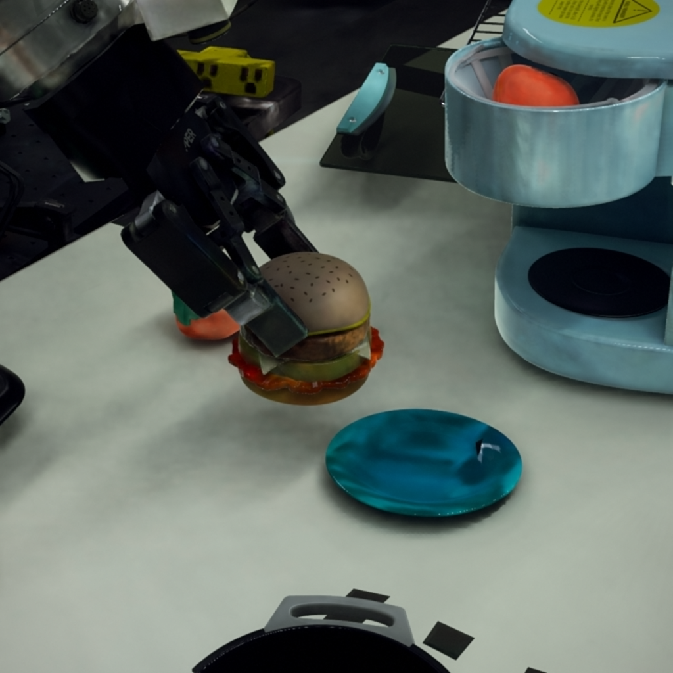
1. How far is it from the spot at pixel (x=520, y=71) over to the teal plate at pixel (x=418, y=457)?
8.3 inches
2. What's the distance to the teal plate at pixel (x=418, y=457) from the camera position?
33.0 inches
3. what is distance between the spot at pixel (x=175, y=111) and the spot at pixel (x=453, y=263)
13.6 inches
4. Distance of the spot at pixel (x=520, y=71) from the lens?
31.8 inches
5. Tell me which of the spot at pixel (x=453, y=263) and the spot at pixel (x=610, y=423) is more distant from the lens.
the spot at pixel (x=453, y=263)
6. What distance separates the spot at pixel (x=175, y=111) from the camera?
28.8 inches
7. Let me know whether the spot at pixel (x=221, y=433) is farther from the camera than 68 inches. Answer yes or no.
no
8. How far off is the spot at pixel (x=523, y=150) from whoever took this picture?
30.5 inches
